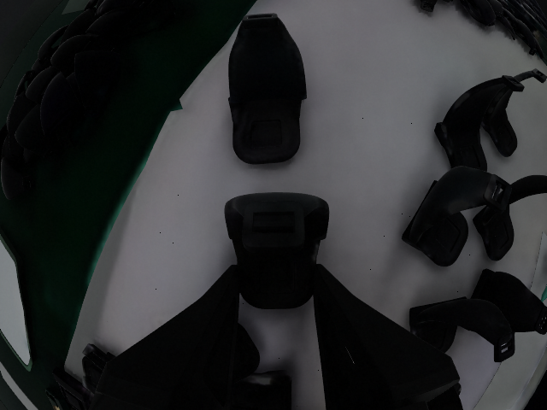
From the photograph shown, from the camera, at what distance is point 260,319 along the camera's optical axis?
0.401 feet

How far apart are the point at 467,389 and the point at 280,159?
9.25 inches

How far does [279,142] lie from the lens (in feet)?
0.424

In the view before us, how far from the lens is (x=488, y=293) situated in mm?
98

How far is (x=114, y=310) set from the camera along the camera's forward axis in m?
0.124

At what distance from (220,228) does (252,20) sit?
102mm

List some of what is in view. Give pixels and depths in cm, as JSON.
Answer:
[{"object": "black cover", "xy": [95, 66], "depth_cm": 12.6}]

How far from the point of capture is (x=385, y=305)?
0.121m

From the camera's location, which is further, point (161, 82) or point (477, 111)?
point (161, 82)

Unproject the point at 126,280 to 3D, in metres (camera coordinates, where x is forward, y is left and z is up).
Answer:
(0.127, 0.093, -0.048)

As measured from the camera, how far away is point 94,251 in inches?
5.16

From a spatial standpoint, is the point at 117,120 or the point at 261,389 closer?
the point at 261,389

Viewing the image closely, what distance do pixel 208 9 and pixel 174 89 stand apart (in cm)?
9.1

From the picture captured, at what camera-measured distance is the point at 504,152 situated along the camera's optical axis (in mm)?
122

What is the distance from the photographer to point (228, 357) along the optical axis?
0.267ft

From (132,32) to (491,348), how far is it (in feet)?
1.334

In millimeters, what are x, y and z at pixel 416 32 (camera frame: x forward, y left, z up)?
(144, -126, 152)
